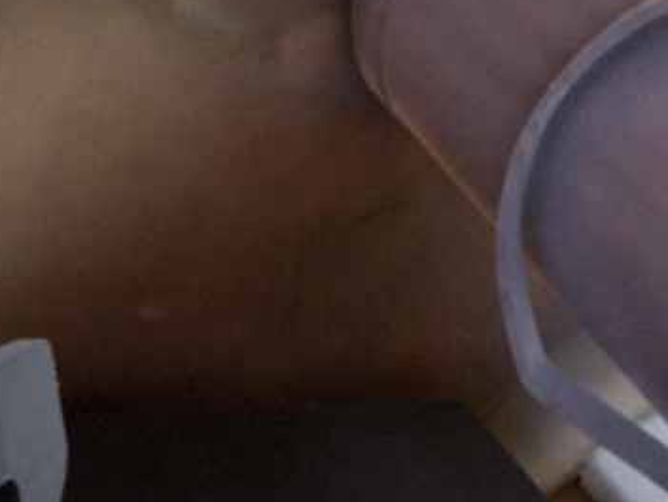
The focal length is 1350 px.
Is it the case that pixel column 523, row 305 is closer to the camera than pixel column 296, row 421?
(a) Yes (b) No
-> (a)
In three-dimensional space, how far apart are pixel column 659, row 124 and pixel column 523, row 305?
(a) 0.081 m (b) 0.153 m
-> (a)
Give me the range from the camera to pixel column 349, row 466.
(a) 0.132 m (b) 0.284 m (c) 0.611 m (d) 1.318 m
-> (c)
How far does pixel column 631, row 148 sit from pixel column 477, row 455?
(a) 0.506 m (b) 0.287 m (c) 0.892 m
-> (b)
